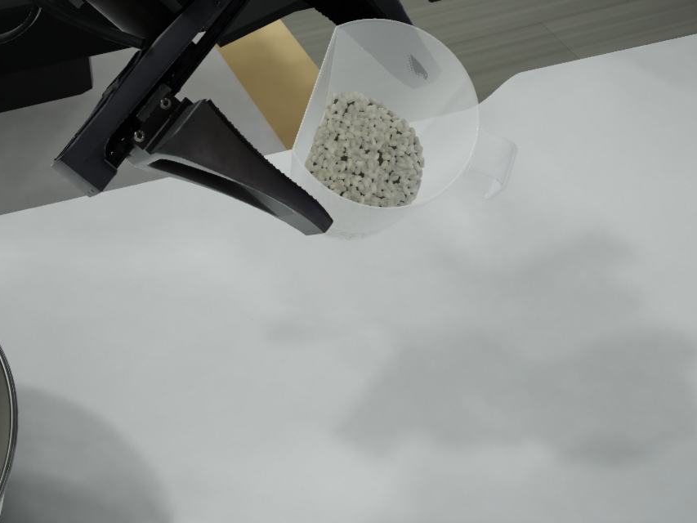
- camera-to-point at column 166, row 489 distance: 0.539m.
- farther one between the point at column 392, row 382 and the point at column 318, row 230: The point at column 392, row 382.
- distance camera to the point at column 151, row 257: 0.644m.
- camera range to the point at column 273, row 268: 0.643m.
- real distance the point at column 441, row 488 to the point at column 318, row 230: 0.157m.
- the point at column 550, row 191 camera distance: 0.699m.
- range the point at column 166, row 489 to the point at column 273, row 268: 0.148m.
